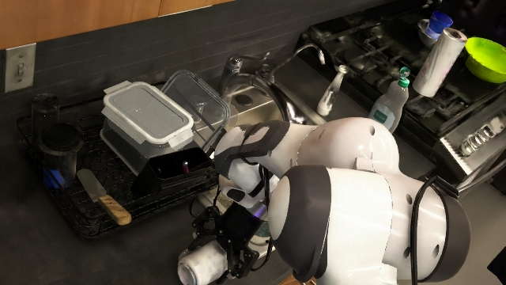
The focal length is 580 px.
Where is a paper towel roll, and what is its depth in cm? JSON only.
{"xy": [447, 48], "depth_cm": 172.2}
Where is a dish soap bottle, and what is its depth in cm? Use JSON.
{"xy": [396, 100], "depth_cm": 164.0}
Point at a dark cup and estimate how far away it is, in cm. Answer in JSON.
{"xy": [64, 139], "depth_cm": 112.7}
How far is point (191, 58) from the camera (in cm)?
160.3
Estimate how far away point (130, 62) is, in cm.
143.0
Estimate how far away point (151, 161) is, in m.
1.17
